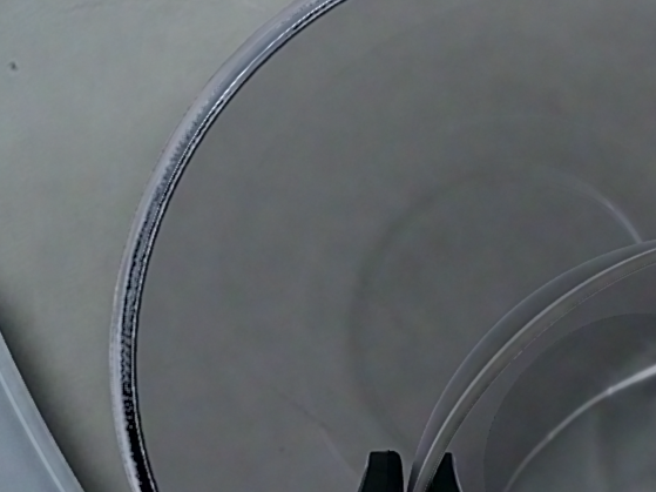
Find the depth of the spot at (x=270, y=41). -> About 11.4 cm.
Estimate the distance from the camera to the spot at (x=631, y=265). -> It's 9.4 cm away.
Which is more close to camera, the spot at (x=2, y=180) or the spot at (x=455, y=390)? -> It's the spot at (x=455, y=390).
